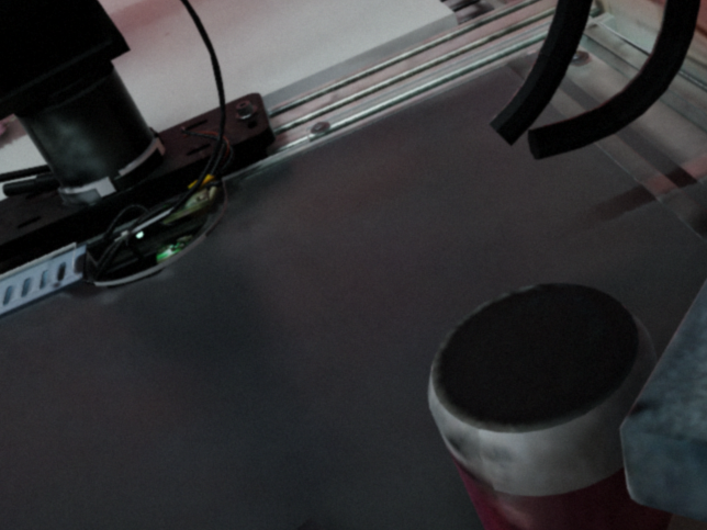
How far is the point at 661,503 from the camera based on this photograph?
184mm

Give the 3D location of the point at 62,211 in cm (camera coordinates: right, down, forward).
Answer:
(-17.2, -3.2, 52.1)

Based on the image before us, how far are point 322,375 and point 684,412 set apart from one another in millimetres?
182

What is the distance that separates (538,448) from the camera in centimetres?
19.7

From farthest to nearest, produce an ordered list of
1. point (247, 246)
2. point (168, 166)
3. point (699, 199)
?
point (168, 166) → point (247, 246) → point (699, 199)

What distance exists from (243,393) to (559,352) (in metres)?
0.171

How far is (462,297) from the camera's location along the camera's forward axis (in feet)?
1.138

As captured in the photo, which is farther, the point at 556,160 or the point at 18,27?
the point at 18,27

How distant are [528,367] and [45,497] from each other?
8.71 inches

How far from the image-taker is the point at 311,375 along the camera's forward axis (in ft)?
1.126

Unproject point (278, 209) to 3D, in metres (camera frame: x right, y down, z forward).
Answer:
(-0.040, -0.030, 0.465)

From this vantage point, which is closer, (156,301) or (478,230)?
(478,230)

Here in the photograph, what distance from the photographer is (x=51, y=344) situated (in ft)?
1.442

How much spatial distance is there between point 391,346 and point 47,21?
0.935ft

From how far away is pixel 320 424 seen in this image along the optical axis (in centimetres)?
31.9

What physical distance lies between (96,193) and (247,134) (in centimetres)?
9.4

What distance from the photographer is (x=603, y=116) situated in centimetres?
32.9

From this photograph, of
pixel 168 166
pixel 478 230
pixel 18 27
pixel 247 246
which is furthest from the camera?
pixel 168 166

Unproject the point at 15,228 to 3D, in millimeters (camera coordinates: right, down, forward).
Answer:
(-200, -21, 525)

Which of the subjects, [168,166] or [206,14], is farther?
[206,14]

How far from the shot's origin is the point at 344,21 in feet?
2.150

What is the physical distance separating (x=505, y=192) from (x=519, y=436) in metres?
0.214

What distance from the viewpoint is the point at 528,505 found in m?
0.210
